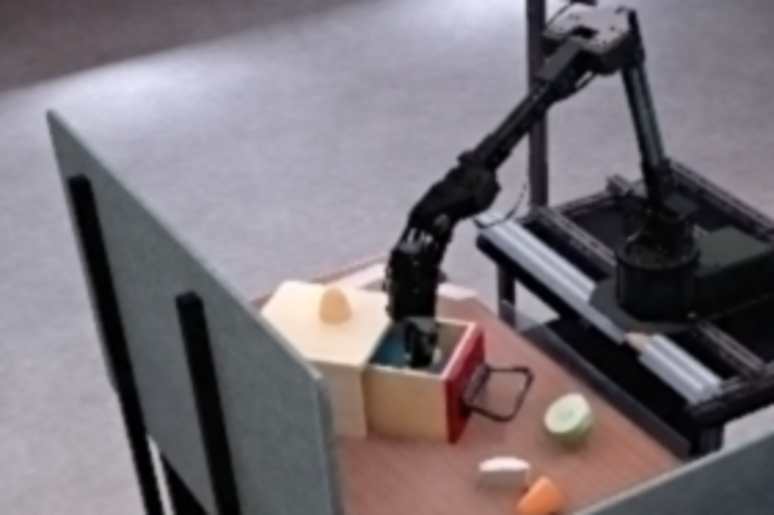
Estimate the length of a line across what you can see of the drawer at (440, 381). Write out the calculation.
Actual size ≈ 18.8 cm
Opposite edges: (361, 381), (531, 381)
Apparent size = 531 - 361 = 170 px
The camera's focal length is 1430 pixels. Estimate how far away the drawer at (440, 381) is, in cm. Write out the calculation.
Depth = focal length × actual size / apparent size = 1430 × 18.8 / 170 = 158.1 cm
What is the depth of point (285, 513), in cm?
138.3
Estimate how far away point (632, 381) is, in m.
2.028
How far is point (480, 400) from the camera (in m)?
1.621
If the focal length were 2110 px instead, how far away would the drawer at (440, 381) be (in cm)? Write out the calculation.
Depth = focal length × actual size / apparent size = 2110 × 18.8 / 170 = 233.3 cm
